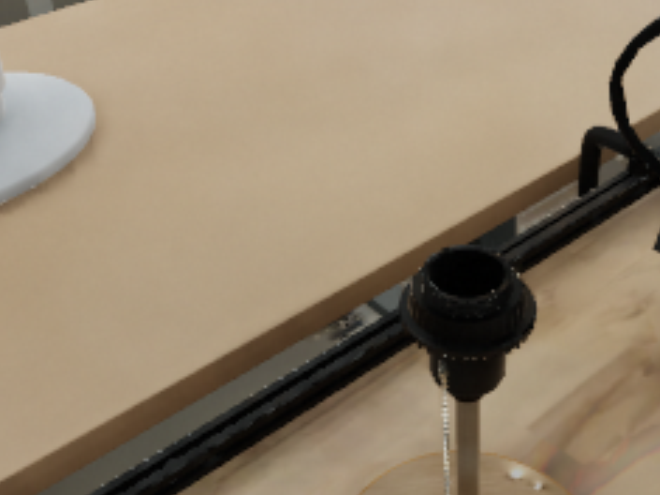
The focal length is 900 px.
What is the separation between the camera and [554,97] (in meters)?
0.90

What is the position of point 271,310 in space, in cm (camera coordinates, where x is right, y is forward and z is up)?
(-4.4, 68.0, -4.4)

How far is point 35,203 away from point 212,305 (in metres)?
0.24

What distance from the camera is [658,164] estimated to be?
1.151ft

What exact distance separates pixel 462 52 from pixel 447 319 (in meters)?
0.71

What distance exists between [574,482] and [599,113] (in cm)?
43.6

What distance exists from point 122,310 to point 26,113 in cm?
32.5

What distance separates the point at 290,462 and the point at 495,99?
0.48 metres

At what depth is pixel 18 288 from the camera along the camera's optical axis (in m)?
0.73

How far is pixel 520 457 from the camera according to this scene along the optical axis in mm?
561

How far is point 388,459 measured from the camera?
0.57 m

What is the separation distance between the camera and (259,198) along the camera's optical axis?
31.59 inches

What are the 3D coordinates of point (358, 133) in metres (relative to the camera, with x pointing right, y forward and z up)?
(0.028, 0.879, 0.114)

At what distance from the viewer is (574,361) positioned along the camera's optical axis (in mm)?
618

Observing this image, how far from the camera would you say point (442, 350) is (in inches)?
13.79

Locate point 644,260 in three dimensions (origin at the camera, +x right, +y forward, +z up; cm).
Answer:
(24.1, 69.4, -0.7)

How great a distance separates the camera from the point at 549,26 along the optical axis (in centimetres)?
104.2
